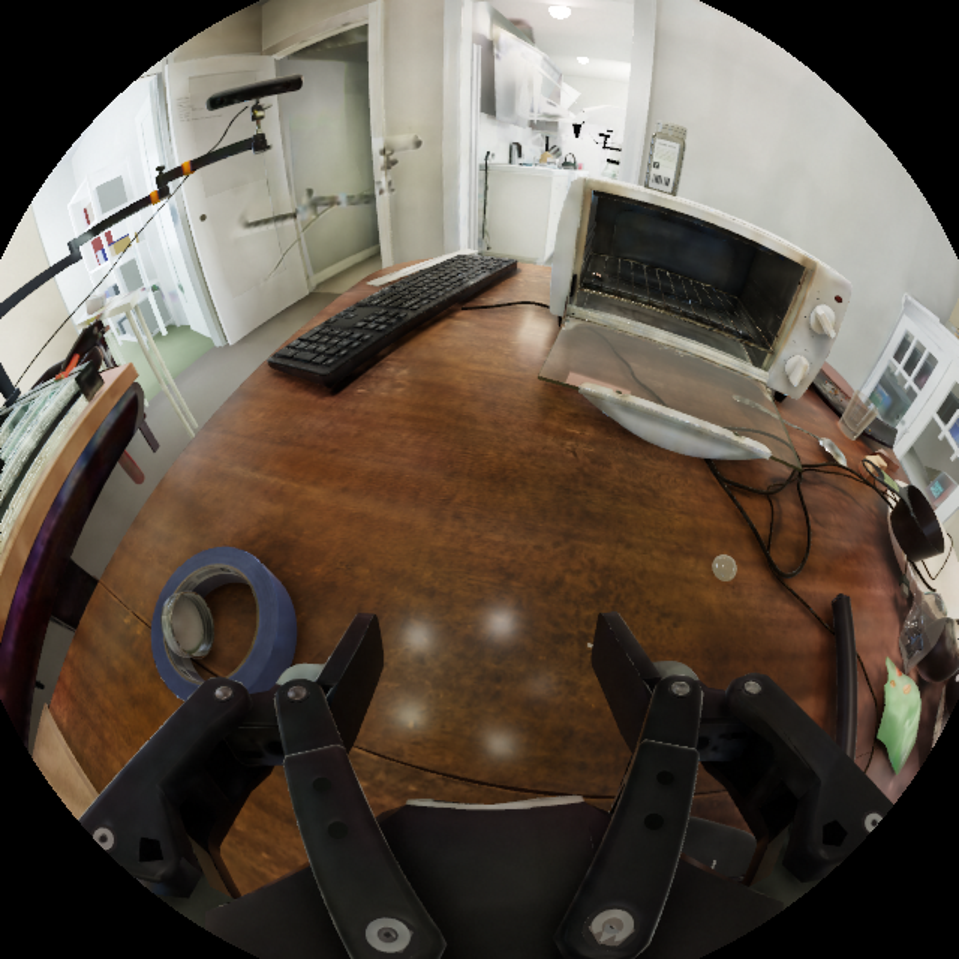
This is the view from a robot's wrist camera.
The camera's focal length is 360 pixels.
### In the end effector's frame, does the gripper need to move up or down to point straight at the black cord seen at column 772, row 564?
down

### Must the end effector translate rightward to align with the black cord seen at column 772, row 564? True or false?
True

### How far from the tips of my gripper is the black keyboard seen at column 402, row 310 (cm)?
42.1

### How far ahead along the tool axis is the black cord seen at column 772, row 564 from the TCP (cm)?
9.7

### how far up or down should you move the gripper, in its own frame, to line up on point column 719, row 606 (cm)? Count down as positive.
5.3

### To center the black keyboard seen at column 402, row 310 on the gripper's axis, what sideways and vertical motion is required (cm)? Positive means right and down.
-10.2, -21.2

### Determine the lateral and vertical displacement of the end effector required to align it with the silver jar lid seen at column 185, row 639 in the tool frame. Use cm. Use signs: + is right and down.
-19.2, 5.8

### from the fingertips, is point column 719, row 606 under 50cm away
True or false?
True

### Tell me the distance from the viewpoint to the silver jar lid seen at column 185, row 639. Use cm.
16.4

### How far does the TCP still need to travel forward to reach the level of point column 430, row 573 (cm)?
10.6

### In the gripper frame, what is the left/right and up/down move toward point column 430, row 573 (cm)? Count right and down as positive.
-3.4, 2.8

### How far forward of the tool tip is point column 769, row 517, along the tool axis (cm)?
13.8

